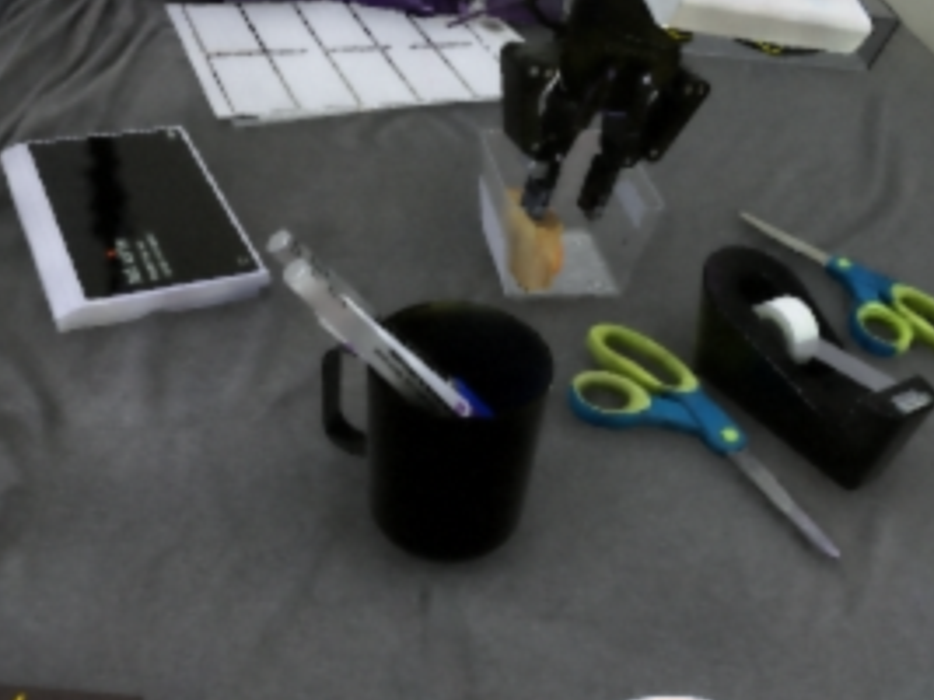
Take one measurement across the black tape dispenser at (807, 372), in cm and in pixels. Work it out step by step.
Actual size ≈ 14.6 cm
Edges: (699, 286), (901, 447)
Size in the image = √((901 − 699)² + (447 − 286)²) = 258 px
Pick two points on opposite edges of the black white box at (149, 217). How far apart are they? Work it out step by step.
Actual size ≈ 12.1 cm
Edges: (28, 240), (227, 204)
Size in the image = √((227 − 28)² + (240 − 204)²) = 202 px
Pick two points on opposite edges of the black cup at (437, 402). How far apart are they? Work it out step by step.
Actual size ≈ 12.3 cm
Edges: (437, 301), (437, 562)
Size in the image = 562 − 301 = 261 px
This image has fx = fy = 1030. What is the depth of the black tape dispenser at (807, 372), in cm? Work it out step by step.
Distance from the camera = focal length × actual size ÷ size in the image = 1030 × 14.6 ÷ 258 = 58.3 cm
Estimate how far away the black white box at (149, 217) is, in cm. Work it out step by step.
Distance from the camera = focal length × actual size ÷ size in the image = 1030 × 12.1 ÷ 202 = 61.7 cm
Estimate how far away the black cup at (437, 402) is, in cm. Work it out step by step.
Distance from the camera = focal length × actual size ÷ size in the image = 1030 × 12.3 ÷ 261 = 48.5 cm
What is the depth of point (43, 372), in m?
0.56
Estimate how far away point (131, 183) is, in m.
0.68
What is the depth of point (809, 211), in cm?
82.4
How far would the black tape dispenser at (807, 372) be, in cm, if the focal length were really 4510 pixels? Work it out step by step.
Distance from the camera = focal length × actual size ÷ size in the image = 4510 × 14.6 ÷ 258 = 255.2 cm
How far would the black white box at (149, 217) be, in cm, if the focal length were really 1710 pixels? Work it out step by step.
Distance from the camera = focal length × actual size ÷ size in the image = 1710 × 12.1 ÷ 202 = 102.4 cm
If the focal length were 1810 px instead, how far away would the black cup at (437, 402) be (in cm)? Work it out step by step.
Distance from the camera = focal length × actual size ÷ size in the image = 1810 × 12.3 ÷ 261 = 85.3 cm
